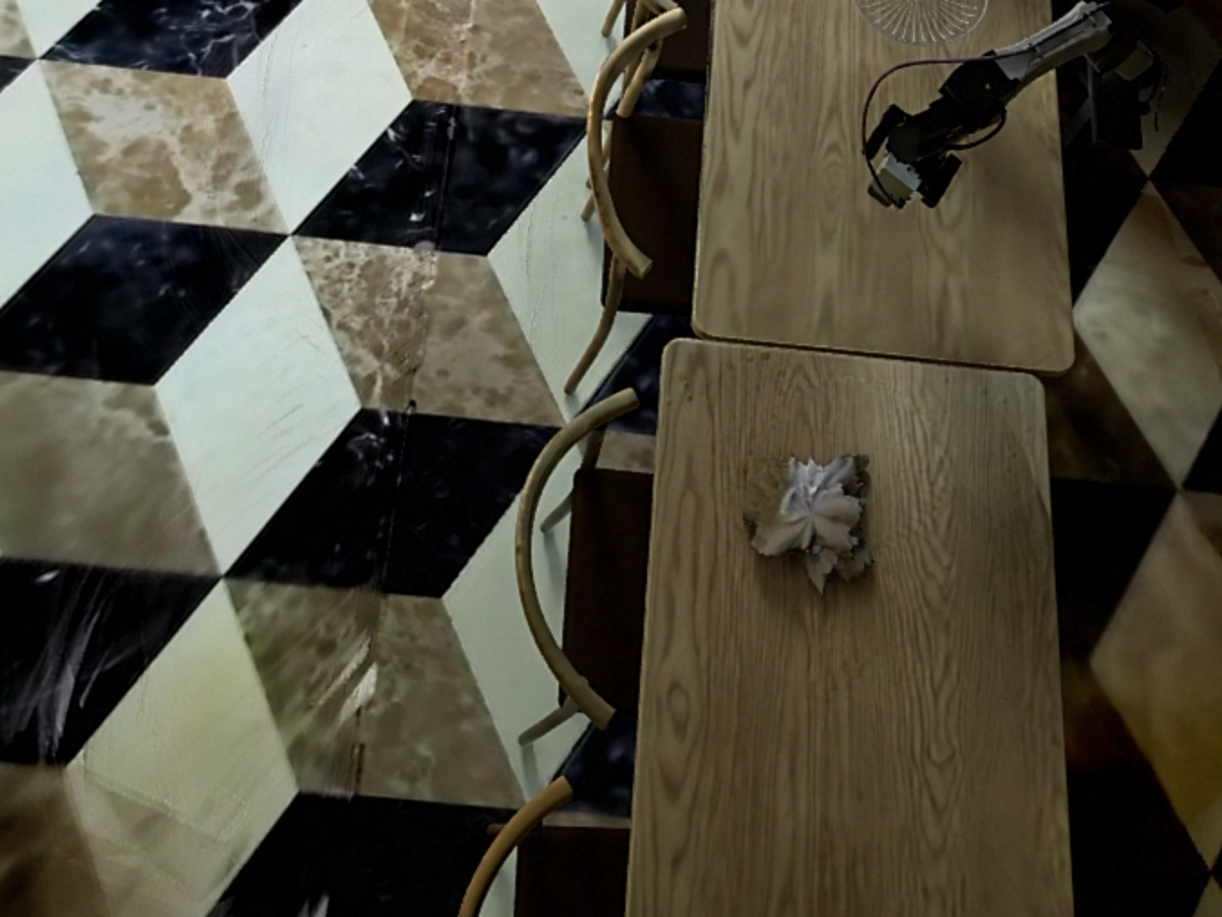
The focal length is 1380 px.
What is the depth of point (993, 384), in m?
2.12
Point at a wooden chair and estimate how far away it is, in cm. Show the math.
Pixel: (601, 583)
Opposite edges: (570, 718), (591, 407)
Size in pixels = √((591 - 570)² + (718 - 407)²) = 312 px
True size ≈ 47.0 cm
Depth = focal length · true size / size in pixels = 1380 · 47.0 / 312 = 207.9 cm
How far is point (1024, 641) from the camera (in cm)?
195.8
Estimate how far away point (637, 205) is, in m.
2.50
